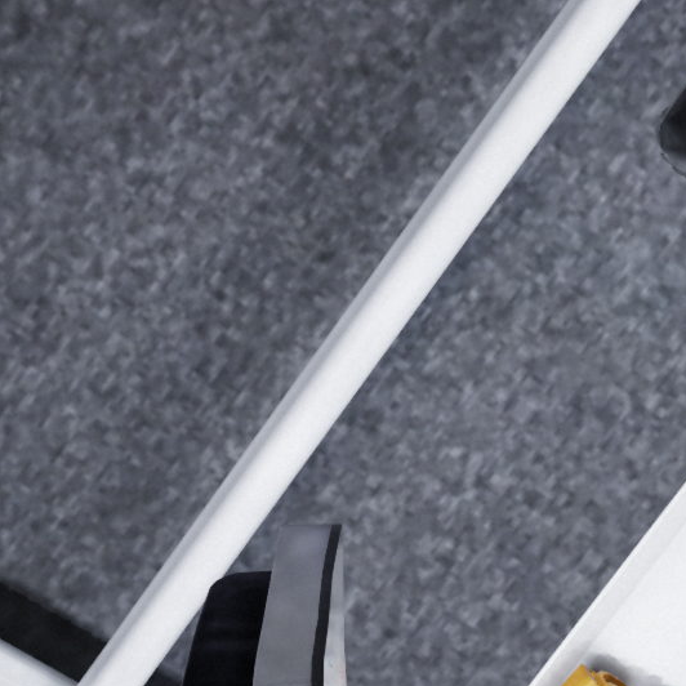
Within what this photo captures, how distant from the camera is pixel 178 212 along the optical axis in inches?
41.69

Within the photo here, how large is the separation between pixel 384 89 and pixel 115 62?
191 millimetres

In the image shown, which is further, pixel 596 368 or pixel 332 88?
pixel 596 368

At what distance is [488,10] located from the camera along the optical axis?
1047 millimetres

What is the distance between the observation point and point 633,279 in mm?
1108

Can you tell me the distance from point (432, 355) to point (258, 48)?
0.856 ft

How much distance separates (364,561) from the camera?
3.747ft

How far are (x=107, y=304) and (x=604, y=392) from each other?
38.3cm

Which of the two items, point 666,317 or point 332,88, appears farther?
point 666,317

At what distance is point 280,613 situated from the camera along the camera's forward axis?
0.441 feet

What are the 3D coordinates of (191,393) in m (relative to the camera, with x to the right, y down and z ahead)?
(-0.112, 0.038, 1.094)

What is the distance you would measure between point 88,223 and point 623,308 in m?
0.405

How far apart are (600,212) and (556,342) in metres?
0.104

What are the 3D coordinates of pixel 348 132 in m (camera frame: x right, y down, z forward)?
(0.004, -0.152, 1.058)

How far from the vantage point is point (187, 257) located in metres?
1.068

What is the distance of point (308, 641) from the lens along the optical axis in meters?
0.129

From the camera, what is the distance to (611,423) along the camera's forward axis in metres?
1.136

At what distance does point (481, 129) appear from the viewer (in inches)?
36.64

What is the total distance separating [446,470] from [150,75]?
14.59 inches

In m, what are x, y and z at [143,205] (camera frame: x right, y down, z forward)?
(-0.142, -0.098, 1.055)
